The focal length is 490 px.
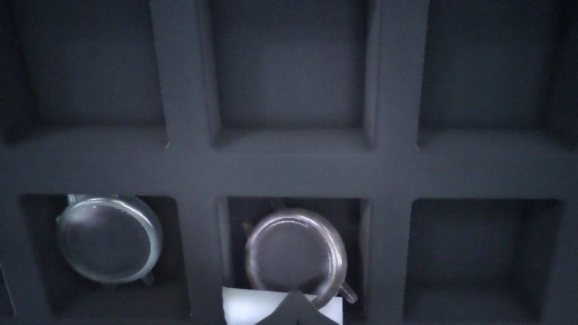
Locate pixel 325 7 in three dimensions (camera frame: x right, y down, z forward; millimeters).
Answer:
(13, -53, 170)

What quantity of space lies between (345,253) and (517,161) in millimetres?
68

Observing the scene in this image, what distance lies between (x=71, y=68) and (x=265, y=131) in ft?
0.240

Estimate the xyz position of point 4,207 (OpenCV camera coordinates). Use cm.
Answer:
(-9.9, 1.6, 17.1)

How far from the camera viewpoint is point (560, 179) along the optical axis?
0.168 meters

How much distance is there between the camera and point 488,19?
0.172 m

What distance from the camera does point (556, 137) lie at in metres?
0.176

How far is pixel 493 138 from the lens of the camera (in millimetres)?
177

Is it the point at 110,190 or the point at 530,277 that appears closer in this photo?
the point at 110,190

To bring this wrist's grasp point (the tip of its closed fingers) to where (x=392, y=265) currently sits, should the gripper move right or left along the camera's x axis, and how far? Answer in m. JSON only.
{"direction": "right", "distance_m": 0.036}

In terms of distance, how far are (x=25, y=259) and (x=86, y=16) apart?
0.090 meters

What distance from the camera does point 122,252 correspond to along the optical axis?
0.193 m

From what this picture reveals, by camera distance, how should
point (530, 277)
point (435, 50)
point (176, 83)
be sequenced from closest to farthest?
point (176, 83) < point (435, 50) < point (530, 277)

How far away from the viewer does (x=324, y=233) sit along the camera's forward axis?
0.594 feet

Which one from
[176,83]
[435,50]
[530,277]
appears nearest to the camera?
[176,83]

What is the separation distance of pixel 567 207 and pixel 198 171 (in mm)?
129

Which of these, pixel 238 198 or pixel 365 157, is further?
pixel 238 198

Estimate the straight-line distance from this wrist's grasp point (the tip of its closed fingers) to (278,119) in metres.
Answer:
0.070

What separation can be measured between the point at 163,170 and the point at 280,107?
49mm

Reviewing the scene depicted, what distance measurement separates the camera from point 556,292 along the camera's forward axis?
0.611 feet

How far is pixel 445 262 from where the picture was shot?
21.1cm

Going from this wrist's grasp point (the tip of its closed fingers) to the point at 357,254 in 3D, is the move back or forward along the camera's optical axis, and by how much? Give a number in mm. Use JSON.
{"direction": "forward", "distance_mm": 26}

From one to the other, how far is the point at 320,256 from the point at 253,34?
0.274 feet

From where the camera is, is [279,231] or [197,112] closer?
[197,112]

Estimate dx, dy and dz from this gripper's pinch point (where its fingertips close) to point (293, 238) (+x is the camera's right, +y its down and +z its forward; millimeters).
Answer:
(0, -25, 2)

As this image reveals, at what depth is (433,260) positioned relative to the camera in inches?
8.29

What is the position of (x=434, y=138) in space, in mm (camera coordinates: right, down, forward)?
(52, -9, 177)
